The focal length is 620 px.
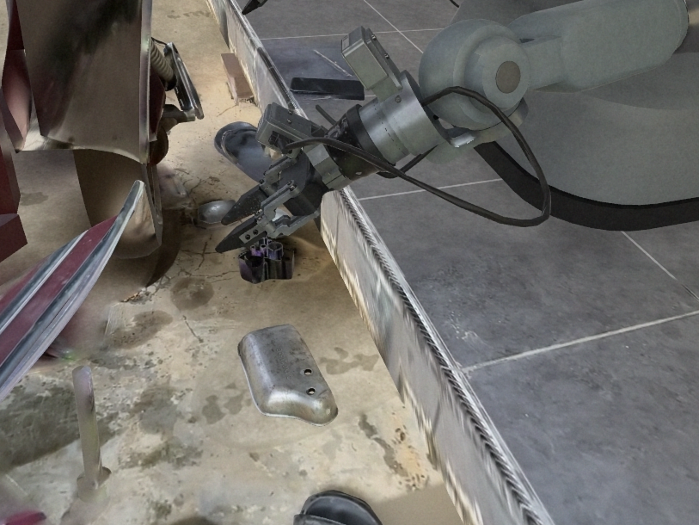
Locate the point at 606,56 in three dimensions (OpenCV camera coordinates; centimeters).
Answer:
(23.6, -18.9, 56.5)

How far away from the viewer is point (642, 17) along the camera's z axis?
573 mm

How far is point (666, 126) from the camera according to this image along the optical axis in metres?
0.84

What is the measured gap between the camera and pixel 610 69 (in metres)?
0.57

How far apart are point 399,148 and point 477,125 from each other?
73 mm

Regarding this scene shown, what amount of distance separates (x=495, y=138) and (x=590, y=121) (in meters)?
0.36

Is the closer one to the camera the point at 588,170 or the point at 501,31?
the point at 501,31

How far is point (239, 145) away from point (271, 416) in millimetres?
799

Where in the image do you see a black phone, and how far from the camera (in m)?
[321, 84], 1.411 m

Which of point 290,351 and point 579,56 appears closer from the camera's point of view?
point 579,56

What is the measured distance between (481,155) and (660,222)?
0.32m

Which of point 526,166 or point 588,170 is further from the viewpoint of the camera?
point 526,166

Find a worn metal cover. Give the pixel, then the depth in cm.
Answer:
(280, 373), 92.5 cm

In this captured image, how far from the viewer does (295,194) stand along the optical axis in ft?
1.92

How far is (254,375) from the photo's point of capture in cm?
93.8

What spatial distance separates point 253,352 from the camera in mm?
964

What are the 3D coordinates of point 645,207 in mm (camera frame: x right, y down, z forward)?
(442, -82, 917)

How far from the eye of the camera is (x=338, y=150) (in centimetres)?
58.0

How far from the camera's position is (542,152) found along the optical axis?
0.94m

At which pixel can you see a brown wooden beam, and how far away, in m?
(230,70), 1.842 m
